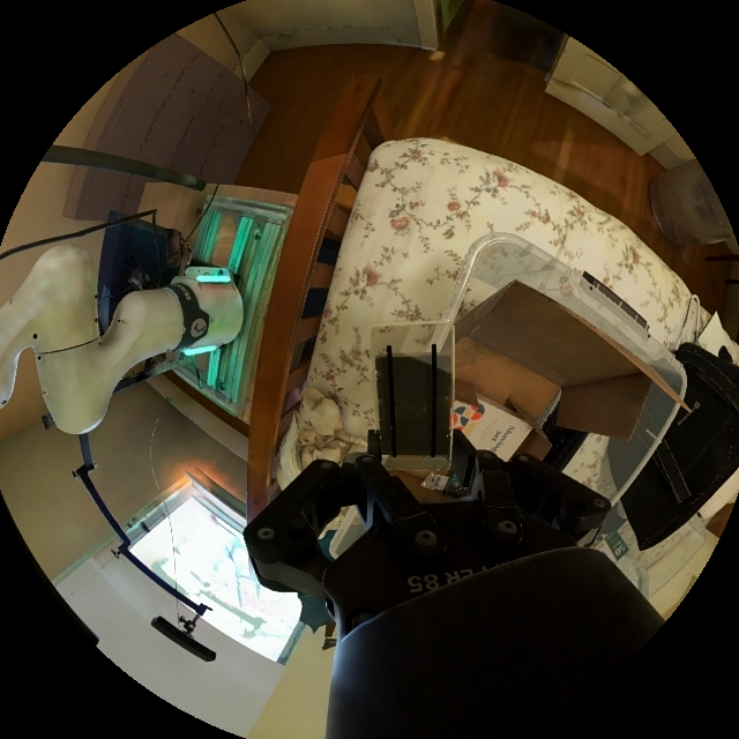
the spot at (353, 218) depth estimate:
48.4 cm
far object the spot at (322, 505) vs the brown cardboard box @ (553, 353):
the brown cardboard box @ (553, 353)
est. distance the brown cardboard box @ (553, 353) to the spot at (134, 438):
205.0 cm
camera-to-spot at (616, 230) distance:
33.9 cm
closest between the spot at (356, 231) and the spot at (134, 438):
the spot at (356, 231)
farther target (the spot at (290, 277), the spot at (357, 273)):
the spot at (357, 273)
